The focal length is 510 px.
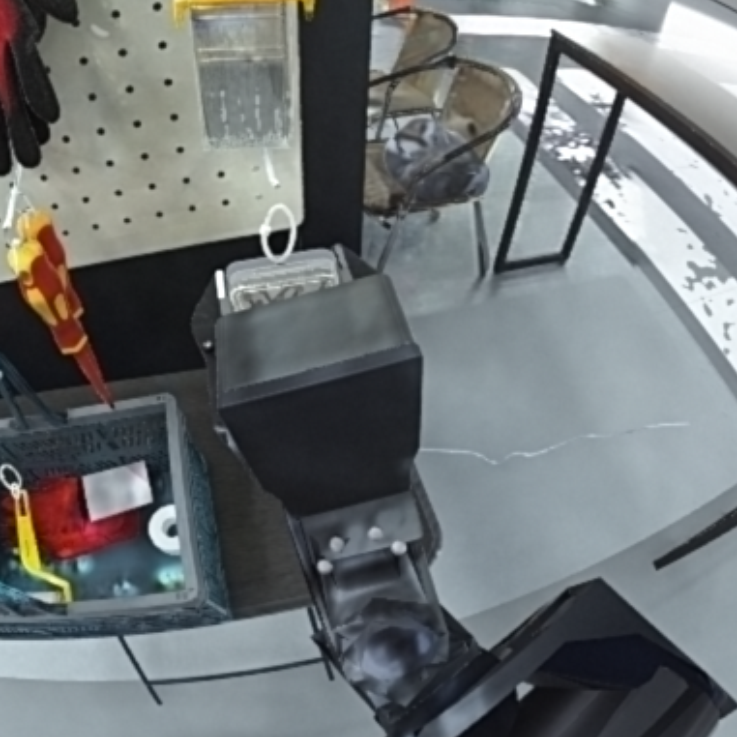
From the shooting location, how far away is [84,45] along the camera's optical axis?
254mm

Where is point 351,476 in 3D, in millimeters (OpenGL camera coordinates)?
(-5, -31, -146)

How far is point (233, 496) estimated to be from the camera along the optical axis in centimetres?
56.8

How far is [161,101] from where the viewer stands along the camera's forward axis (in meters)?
0.309

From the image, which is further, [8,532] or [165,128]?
[8,532]

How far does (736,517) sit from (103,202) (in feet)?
4.070

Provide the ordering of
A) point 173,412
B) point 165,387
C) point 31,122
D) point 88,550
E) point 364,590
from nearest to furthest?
point 364,590 < point 31,122 < point 173,412 < point 88,550 < point 165,387

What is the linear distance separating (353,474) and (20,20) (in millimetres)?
272

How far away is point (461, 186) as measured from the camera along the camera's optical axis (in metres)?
1.312

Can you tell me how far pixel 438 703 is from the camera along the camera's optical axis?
151mm

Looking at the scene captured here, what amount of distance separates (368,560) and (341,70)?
371 millimetres

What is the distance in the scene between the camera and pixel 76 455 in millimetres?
497

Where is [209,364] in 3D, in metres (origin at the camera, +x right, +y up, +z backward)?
(-0.081, 0.000, -0.252)

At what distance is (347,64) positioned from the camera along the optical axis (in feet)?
1.193

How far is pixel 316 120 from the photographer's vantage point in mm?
404

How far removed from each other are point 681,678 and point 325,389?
0.545 feet

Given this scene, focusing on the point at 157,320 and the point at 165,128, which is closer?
the point at 165,128

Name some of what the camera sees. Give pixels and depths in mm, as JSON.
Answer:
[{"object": "blue grey basket", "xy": [190, 587], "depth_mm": 365}, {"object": "clear pack", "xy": [246, 287], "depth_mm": 276}, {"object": "red gloves", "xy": [68, 534], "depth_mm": 489}]
